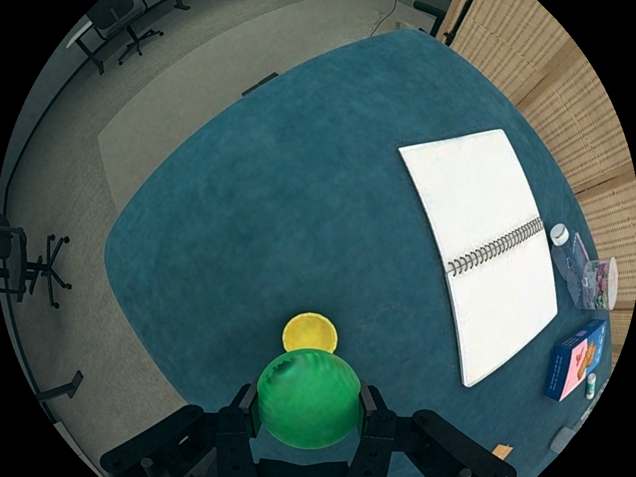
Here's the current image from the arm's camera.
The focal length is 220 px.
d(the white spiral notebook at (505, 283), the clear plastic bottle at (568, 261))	145 mm
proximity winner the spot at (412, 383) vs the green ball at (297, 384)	the green ball at (297, 384)
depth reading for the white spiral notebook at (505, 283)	198 mm
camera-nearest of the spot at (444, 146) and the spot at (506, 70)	the spot at (444, 146)
